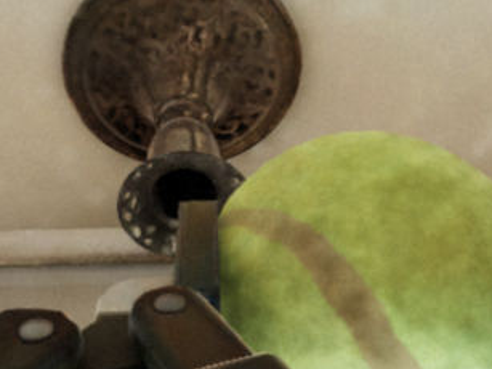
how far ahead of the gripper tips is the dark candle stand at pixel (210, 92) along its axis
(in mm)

138

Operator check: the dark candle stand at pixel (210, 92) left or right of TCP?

left

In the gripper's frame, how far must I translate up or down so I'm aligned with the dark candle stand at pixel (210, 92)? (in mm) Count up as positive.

-11

